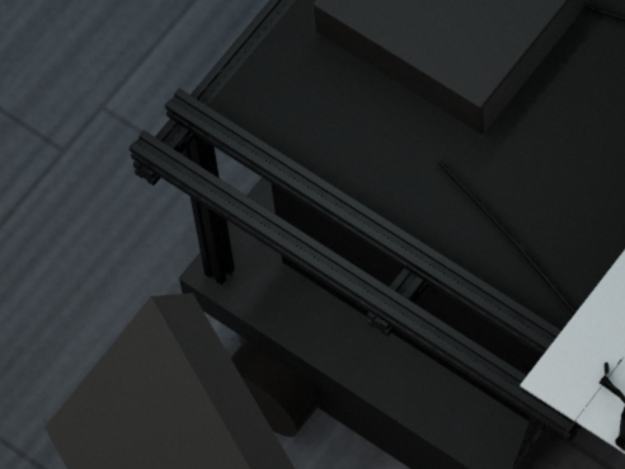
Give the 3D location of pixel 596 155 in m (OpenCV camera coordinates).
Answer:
(0.349, -0.097, 4.592)

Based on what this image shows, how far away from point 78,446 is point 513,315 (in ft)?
4.378

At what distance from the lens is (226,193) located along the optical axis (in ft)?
15.009

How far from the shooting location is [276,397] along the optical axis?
5112 millimetres

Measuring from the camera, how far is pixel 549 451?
5.194m

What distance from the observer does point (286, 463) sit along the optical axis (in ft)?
10.181

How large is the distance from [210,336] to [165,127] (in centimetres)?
151.2

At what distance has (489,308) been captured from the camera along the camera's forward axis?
4.481 meters

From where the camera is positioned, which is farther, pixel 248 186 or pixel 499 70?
pixel 248 186

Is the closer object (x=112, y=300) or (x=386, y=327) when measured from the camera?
(x=386, y=327)

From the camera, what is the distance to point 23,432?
5.251 meters

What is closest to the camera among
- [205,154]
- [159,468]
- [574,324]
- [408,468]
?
[159,468]

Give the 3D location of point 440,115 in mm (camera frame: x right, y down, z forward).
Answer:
(158, -148, 4629)

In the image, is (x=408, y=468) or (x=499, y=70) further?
(x=408, y=468)

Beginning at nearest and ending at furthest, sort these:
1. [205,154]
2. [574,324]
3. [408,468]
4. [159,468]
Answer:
[159,468] < [574,324] < [205,154] < [408,468]

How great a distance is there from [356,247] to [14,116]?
2.714 ft

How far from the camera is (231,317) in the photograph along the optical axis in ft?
16.572

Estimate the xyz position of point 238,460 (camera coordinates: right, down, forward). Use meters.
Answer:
(-0.061, 0.187, 3.083)

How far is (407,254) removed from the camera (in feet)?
14.826

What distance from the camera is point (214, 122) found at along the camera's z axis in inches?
181.92

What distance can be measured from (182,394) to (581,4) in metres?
1.654

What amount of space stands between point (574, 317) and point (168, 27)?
4.132ft

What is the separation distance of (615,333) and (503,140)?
309 millimetres
